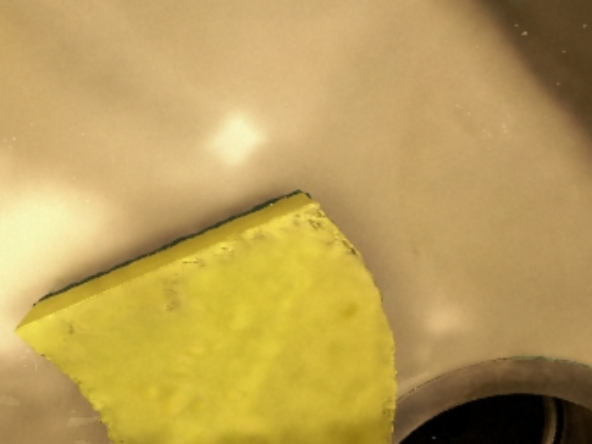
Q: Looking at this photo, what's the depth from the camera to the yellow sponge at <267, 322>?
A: 10.4 cm
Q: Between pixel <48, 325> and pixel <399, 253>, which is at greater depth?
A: pixel <399, 253>
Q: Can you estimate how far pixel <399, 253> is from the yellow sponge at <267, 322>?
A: 4.2 cm
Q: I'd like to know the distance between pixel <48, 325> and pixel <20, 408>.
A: 4.4 cm
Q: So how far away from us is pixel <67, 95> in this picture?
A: 10.3 cm
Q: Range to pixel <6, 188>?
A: 10.6 cm
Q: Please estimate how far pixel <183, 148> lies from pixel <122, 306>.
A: 3.9 cm
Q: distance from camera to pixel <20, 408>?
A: 12.2 cm
